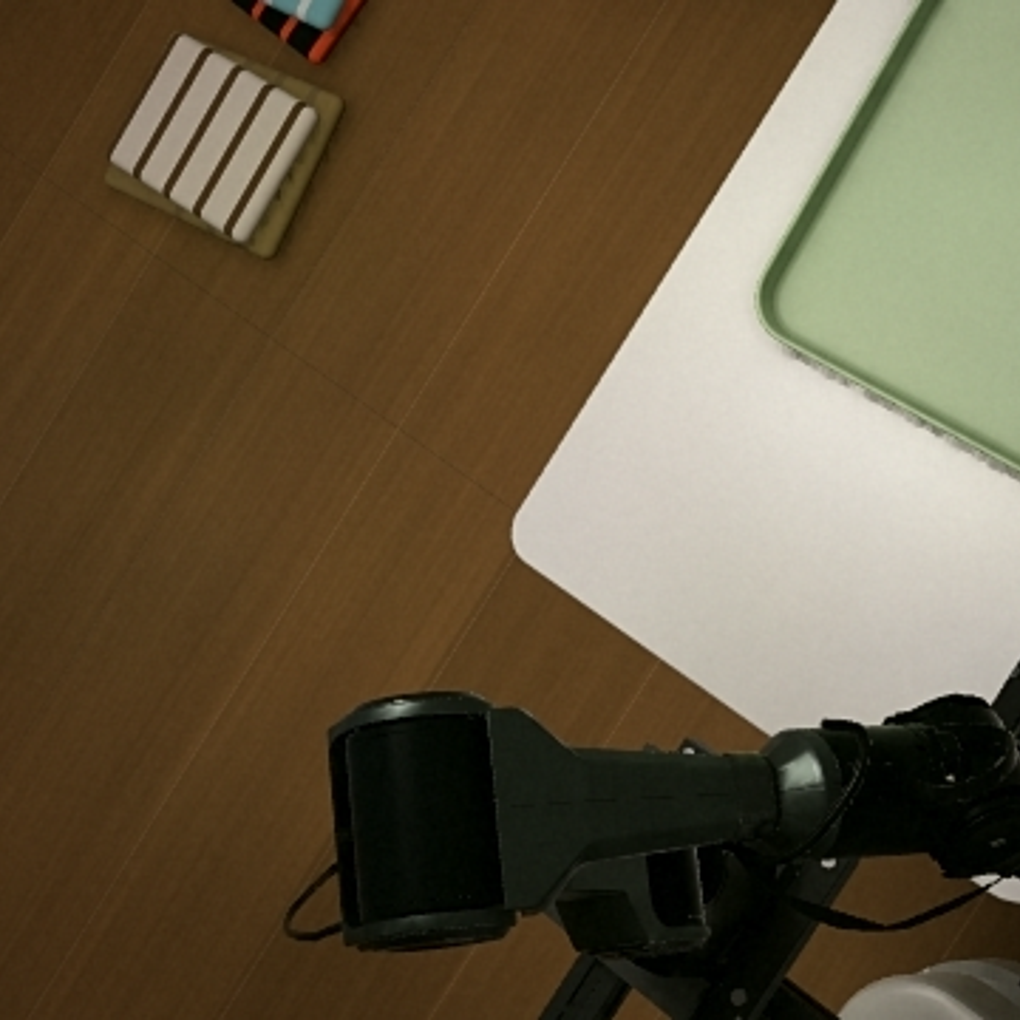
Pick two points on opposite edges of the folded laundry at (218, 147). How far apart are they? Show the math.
True size ≈ 19.8 cm
Edges: (184, 221), (258, 62)
Size in the image = √((258 − 184)² + (221 − 62)²) = 175 px
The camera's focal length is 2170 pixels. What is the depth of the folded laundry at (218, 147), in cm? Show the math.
Distance from the camera = focal length × true size / size in the image = 2170 × 19.8 / 175 = 245.5 cm
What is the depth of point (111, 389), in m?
2.484
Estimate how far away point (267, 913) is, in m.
2.291
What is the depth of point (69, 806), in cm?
240.9
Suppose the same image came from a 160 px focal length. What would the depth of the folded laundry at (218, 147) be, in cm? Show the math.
Distance from the camera = focal length × true size / size in the image = 160 × 19.8 / 175 = 18.1 cm
